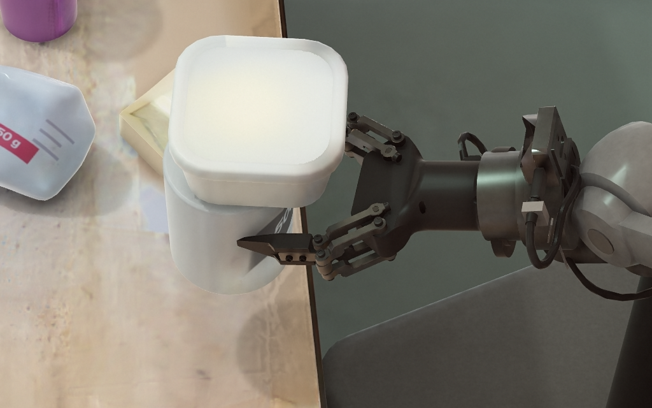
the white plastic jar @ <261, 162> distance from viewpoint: 1.45 m.
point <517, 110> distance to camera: 2.98 m.
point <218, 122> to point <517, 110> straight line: 1.55 m.
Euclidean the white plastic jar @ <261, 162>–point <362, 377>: 0.99 m.
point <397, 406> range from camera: 2.39 m.
